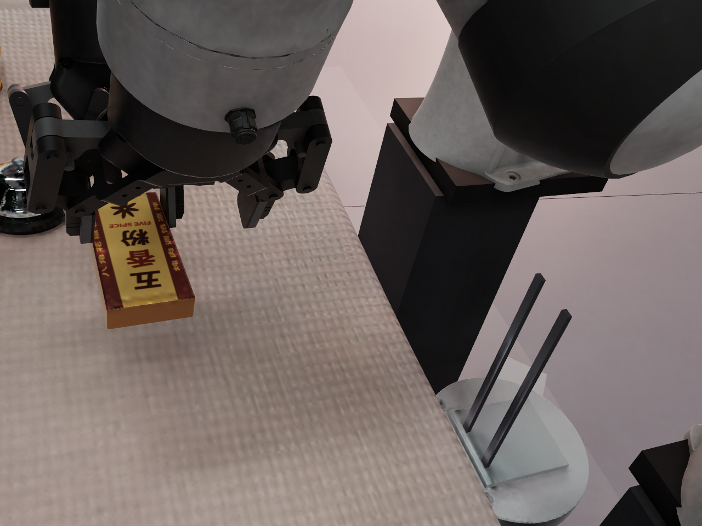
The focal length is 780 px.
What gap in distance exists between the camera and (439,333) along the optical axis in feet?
3.326

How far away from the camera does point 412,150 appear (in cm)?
88.8

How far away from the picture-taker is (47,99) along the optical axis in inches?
19.64

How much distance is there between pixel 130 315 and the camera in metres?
0.498

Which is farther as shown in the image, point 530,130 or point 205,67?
point 205,67

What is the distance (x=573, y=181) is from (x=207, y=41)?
691mm

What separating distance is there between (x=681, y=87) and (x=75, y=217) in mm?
304

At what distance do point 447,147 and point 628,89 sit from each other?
24.99 inches

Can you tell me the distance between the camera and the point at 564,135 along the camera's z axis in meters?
0.222

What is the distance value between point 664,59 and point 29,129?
0.273 meters

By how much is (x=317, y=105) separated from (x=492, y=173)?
1.565 feet

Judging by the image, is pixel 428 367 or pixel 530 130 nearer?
pixel 530 130

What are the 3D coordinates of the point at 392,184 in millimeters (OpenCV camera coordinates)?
(49, -93, 925)

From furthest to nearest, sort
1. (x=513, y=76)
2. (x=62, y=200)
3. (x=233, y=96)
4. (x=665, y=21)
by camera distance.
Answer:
(x=62, y=200) → (x=233, y=96) → (x=513, y=76) → (x=665, y=21)

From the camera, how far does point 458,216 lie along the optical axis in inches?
34.10

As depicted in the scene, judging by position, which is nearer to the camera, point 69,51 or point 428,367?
point 69,51

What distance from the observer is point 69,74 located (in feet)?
1.615

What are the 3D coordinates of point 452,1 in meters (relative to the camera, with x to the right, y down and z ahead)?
(0.031, -0.081, 0.239)

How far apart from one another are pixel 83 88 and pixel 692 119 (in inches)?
15.65

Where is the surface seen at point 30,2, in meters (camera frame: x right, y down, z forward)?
(-0.221, -0.179, 0.533)

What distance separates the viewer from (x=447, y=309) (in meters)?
0.983

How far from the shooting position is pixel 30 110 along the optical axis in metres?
0.490

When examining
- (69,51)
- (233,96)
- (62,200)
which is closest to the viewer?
(233,96)
